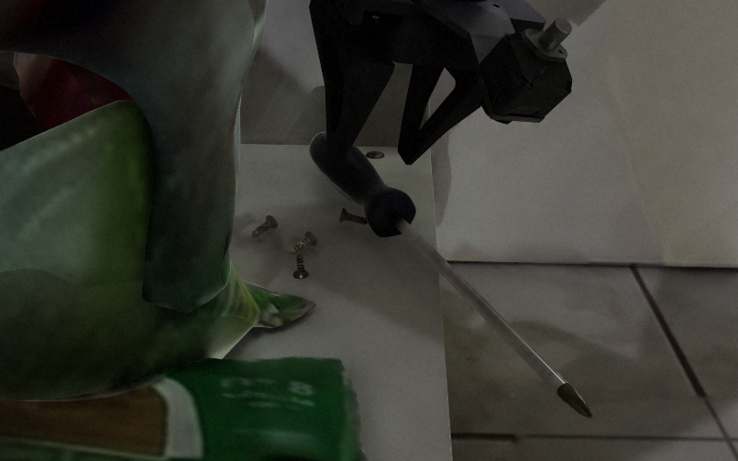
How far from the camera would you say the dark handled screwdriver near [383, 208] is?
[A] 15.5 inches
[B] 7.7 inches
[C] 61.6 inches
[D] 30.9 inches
A
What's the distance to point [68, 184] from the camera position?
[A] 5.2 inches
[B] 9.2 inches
B
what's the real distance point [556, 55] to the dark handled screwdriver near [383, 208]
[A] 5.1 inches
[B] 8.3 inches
A
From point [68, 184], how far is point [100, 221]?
0.6 inches.
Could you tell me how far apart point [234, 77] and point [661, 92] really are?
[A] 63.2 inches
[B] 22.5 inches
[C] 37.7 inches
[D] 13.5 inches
B
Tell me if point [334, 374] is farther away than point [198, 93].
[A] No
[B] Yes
B
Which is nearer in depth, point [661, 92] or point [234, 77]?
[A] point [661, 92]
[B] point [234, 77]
B
